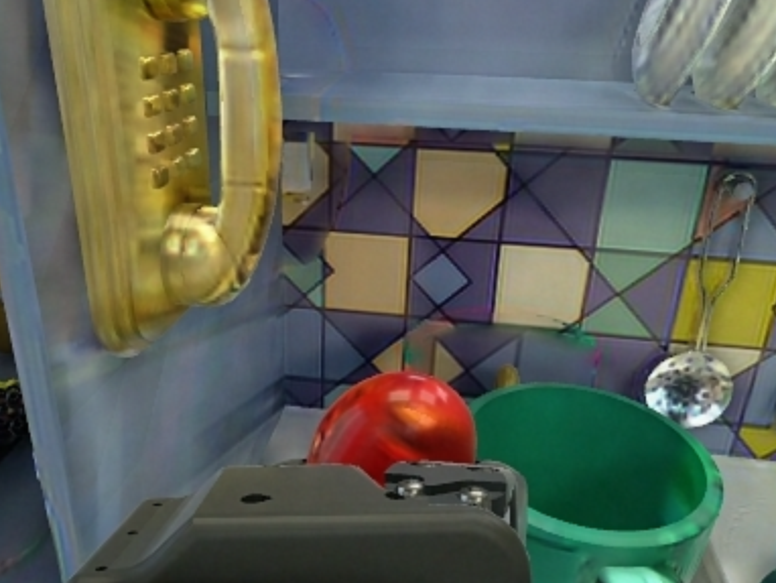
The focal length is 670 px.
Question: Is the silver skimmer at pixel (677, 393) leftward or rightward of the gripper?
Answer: right

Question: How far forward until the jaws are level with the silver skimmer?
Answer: 201 mm

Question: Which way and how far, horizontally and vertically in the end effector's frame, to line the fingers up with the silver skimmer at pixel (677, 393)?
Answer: right 182 mm / down 16 mm

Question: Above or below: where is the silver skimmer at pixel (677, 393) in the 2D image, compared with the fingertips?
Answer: above

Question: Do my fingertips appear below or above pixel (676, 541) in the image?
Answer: above

